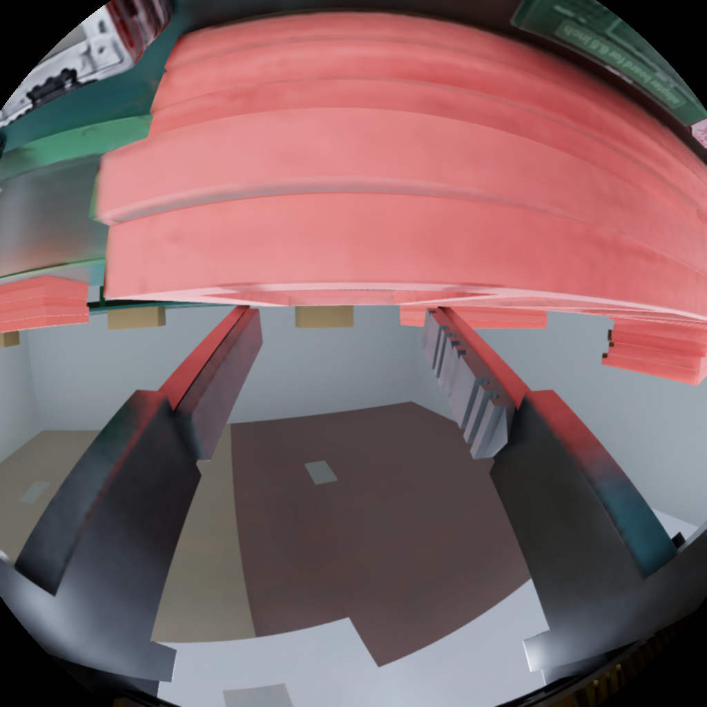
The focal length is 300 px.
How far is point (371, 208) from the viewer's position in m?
0.057

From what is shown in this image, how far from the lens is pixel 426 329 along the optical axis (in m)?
0.078

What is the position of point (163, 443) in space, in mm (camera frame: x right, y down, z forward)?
(-26, 13, 34)

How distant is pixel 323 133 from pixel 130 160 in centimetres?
5.0

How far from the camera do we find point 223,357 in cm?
5.2

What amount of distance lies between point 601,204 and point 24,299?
77.3 cm

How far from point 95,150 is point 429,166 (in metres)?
0.189

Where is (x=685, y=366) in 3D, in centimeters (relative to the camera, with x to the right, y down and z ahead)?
(49.5, 1.9, 23.6)

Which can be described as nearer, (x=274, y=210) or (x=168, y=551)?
(x=168, y=551)

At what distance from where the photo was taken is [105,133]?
86mm

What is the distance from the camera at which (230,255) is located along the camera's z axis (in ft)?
0.188

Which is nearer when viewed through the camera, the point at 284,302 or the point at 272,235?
the point at 272,235

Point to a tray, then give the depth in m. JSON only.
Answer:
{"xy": [480, 317], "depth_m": 0.697}

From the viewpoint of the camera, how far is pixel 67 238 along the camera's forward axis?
0.216 m

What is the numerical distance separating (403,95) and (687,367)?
1.713ft

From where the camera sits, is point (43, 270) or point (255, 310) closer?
point (255, 310)

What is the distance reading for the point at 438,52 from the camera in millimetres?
53

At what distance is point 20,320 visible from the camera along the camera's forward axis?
0.315 m
